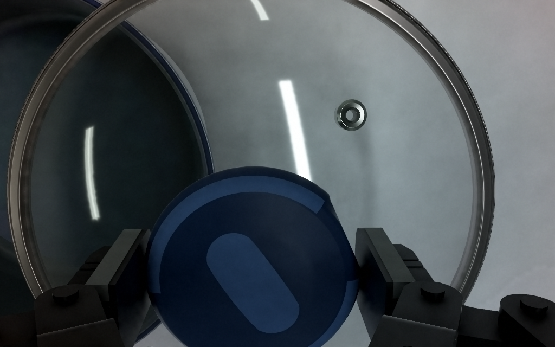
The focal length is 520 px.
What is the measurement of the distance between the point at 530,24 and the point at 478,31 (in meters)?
0.03

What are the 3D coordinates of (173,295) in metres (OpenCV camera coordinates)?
(-0.027, 0.032, 0.137)

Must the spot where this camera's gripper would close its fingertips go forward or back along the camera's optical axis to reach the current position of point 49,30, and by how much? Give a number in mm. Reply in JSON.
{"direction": "forward", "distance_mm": 122}

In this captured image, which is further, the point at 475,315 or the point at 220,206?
the point at 220,206

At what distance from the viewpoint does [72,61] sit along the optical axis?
0.17 metres

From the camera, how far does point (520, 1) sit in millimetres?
288

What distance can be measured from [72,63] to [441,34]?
0.667ft

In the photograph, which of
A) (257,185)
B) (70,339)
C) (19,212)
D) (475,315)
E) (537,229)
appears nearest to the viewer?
(70,339)

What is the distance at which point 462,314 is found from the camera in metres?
0.11

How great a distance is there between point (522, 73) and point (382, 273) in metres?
0.23

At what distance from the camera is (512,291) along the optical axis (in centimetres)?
33.3

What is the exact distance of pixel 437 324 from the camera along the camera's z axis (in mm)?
97

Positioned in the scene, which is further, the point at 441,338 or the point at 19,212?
the point at 19,212

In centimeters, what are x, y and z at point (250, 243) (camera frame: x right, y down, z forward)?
(-0.7, 1.8, 13.3)

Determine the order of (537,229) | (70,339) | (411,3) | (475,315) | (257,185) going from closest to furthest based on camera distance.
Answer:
(70,339), (475,315), (257,185), (411,3), (537,229)

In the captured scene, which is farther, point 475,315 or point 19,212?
point 19,212

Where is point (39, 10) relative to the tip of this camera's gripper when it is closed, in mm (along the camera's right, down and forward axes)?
(-113, -108, 113)

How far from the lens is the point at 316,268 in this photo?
13.6 centimetres

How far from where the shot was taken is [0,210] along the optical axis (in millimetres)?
296

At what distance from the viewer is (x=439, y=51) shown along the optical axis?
0.559 feet

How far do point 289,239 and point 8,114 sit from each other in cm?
21.6

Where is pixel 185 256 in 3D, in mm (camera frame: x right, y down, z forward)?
(-24, 21, 134)

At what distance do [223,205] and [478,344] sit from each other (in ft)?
0.22

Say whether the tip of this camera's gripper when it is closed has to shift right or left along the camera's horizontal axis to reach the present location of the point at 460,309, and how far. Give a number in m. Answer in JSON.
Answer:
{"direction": "right", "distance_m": 0.042}

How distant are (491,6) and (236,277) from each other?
0.763 ft

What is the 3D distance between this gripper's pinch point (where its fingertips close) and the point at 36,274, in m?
0.09

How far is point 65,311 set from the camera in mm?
101
